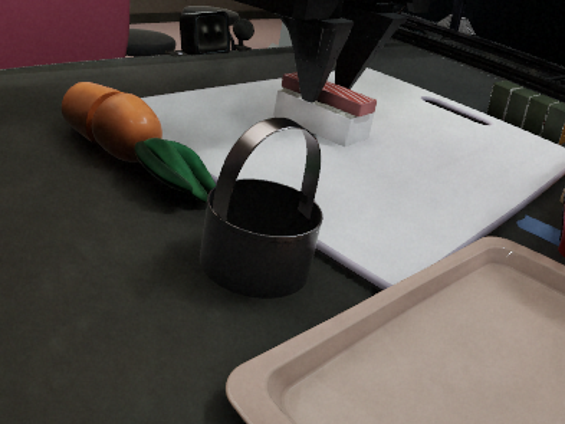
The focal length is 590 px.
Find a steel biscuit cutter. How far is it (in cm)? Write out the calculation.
Pixel: (276, 243)
Endpoints: (253, 297), (277, 117)
Apparent size = sqrt((277 - 253)**2 + (297 - 117)**2) = 182 px
Physical size ~ 8.2 cm
Depth = focal length * physical size / apparent size = 590 * 8.2 / 182 = 26.6 cm
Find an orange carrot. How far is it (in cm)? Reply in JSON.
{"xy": [122, 132], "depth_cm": 35.7}
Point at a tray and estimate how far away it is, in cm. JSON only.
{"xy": [501, 417], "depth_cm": 20.0}
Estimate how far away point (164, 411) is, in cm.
19.7
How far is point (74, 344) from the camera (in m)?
0.222
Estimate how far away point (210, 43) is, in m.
0.647
